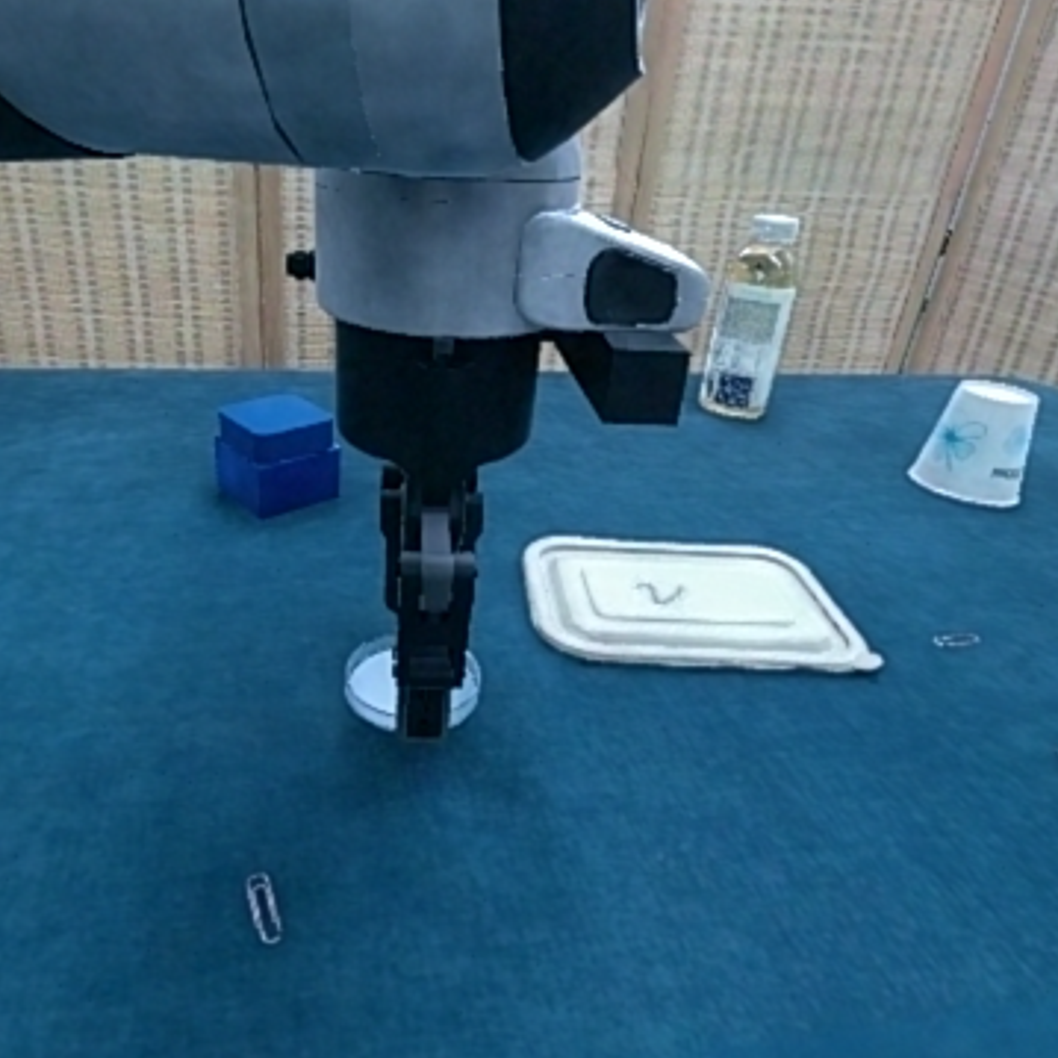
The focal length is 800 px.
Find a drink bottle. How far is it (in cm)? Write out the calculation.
Location: (732, 384)
Edges: (732, 415), (772, 239)
Size in pixels = √((772 - 732)² + (415 - 239)²) = 180 px
Actual size ≈ 16.1 cm
Distance from the camera = focal length · actual size / size in pixels = 800 · 16.1 / 180 = 71.6 cm
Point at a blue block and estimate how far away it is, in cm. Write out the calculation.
Location: (281, 473)
Edges: (215, 456), (338, 456)
Size in pixels = 338 - 215 = 123 px
Actual size ≈ 8.5 cm
Distance from the camera = focal length · actual size / size in pixels = 800 · 8.5 / 123 = 55.3 cm
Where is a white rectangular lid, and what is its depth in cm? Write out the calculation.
Location: (670, 587)
Edges: (527, 596), (839, 612)
Size in pixels = √((839 - 527)² + (612 - 596)²) = 312 px
Actual size ≈ 18.3 cm
Distance from the camera = focal length · actual size / size in pixels = 800 · 18.3 / 312 = 46.9 cm
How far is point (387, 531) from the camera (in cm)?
30.1
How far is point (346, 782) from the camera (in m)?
0.335
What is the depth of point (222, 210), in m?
0.979
